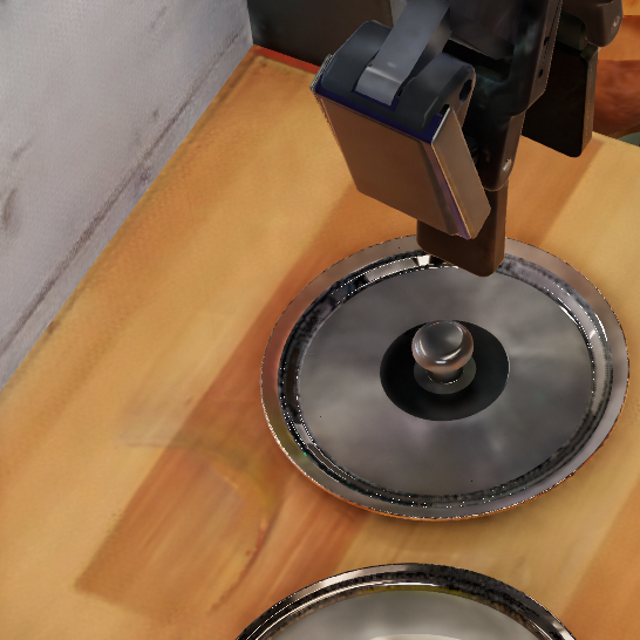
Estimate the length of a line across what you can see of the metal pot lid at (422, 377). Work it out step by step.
True size ≈ 10.1 cm
Edges: (260, 377), (629, 377)
Size in pixels = 629 - 260 = 369 px
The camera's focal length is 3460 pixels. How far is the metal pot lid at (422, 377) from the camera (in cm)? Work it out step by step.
Distance from the camera = focal length × true size / size in pixels = 3460 × 10.1 / 369 = 94.7 cm
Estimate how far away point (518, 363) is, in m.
0.94
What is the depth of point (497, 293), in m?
0.96
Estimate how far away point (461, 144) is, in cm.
77.1
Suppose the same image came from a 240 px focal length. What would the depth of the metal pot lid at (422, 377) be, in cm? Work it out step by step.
Distance from the camera = focal length × true size / size in pixels = 240 × 10.1 / 369 = 6.6 cm
